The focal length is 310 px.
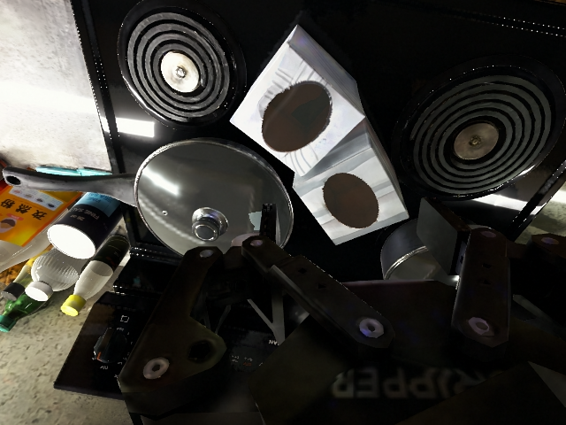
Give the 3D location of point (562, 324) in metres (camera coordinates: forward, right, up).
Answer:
(0.105, 0.094, -0.038)

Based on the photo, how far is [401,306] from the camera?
8.9 cm

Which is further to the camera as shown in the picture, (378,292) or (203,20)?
(203,20)

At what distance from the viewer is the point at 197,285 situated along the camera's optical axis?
0.318ft

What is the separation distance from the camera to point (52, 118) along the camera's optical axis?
1.911 feet

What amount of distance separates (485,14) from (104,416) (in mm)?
863

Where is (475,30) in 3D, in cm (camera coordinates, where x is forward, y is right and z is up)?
(38.9, 23.9, 22.6)

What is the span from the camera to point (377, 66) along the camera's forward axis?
42.7 cm

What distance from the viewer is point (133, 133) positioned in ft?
1.742

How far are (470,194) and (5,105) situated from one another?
84.6cm

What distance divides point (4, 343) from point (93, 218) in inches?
13.48

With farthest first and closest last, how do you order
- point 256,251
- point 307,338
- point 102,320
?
1. point 102,320
2. point 256,251
3. point 307,338

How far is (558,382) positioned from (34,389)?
0.817 metres

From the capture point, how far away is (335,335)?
77mm

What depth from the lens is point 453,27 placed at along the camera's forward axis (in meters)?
0.390

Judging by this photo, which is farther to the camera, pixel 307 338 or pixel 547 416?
pixel 307 338

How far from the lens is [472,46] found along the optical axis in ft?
1.312

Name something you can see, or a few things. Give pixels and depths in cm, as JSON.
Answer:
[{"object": "clear plastic bottle", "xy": [68, 273], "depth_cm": 60.5}, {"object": "black frying pan", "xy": [109, 185], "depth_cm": 51.0}, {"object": "white tissue dispenser", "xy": [298, 81], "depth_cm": 32.5}]
